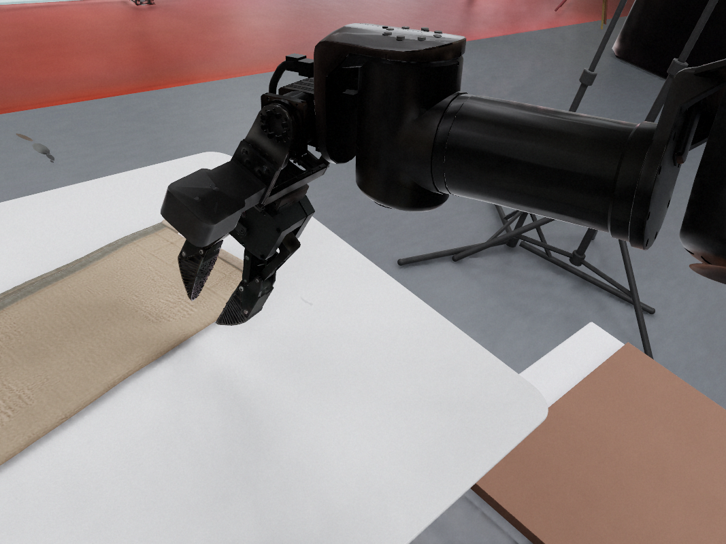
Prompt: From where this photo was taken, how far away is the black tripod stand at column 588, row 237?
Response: 253.0cm.

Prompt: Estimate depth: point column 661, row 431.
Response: 142.6cm.

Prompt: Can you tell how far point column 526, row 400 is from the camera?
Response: 90.4cm.

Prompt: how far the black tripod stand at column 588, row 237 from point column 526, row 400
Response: 172.8cm.

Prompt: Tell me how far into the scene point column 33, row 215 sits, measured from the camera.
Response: 91.0cm.

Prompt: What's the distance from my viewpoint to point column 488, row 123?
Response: 54.5cm.

